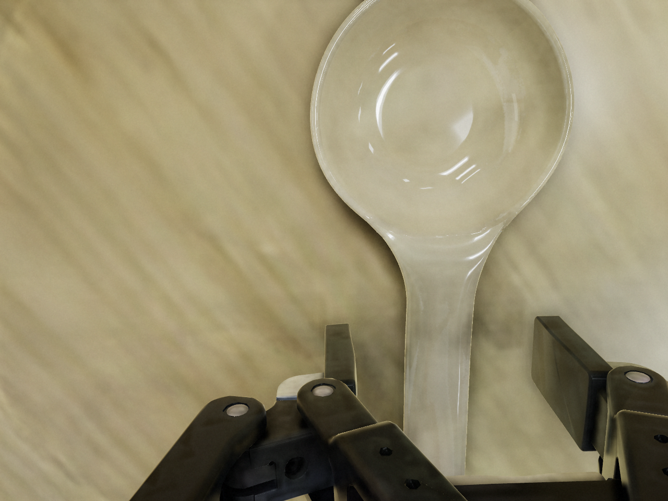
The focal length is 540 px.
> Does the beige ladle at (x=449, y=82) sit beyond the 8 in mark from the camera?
no
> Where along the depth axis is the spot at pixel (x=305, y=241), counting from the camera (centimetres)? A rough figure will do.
17 cm
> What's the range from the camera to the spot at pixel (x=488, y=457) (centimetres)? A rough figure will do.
19 cm
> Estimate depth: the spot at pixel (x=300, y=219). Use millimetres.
164 mm
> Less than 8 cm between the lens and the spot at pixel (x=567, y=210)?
no
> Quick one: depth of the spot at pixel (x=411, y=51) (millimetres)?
148 mm
